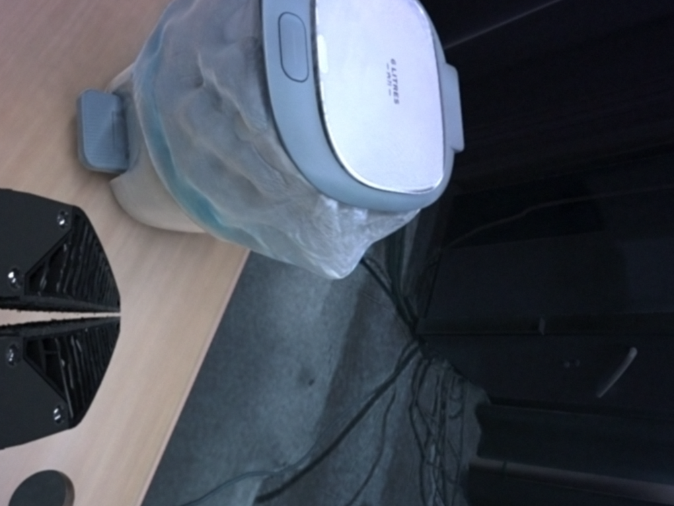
- the whitish container @ (322, 236) depth (centimeters): 41.4
- the spot at (377, 130) depth (centimeters): 39.2
- the spot at (3, 231) depth (centimeters): 12.1
